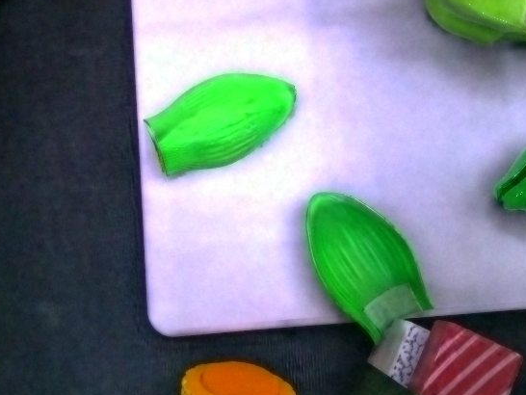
[request] What is the longest measurement of the husk leaf at (195, 138)?
[reply] 5.8 cm
[request] Ignore everything else; how wide is the husk leaf at (195, 138)?
[reply] 3.4 cm
[request] From where this photo was taken, how far away is the husk leaf at (195, 138)?
[reply] 17.4 cm
